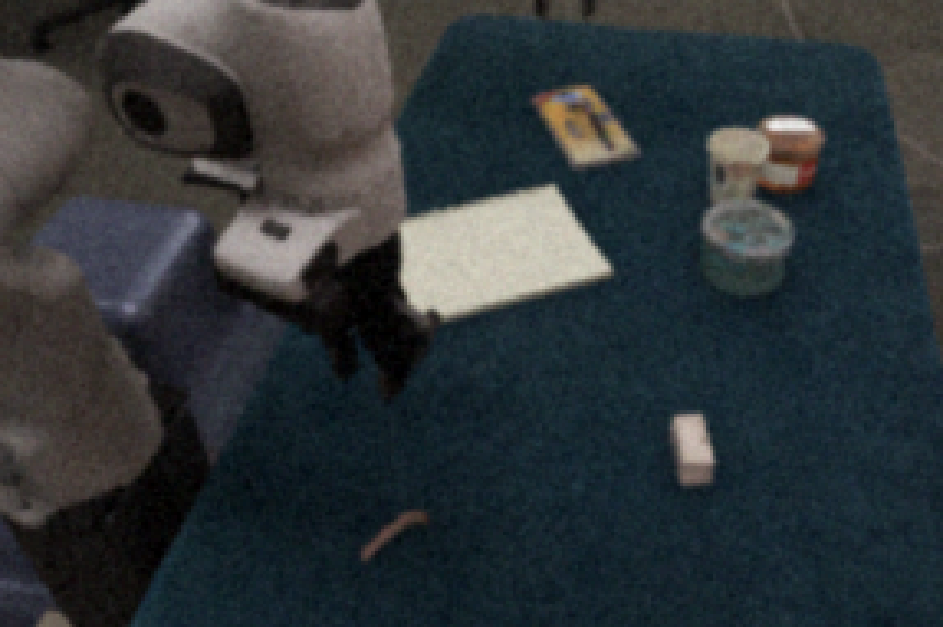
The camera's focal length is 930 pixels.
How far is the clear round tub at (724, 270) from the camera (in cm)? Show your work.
True span: about 9.0 cm
Edge pixels: (700, 267), (781, 276)
Span in pixels = sqrt((781 - 700)^2 + (276 - 267)^2) = 81 px
Distance from the camera = focal length * true span / span in pixels = 930 * 9.0 / 81 = 103.3 cm
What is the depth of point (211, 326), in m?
1.217
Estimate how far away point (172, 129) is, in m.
0.545
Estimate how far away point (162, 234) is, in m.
1.141
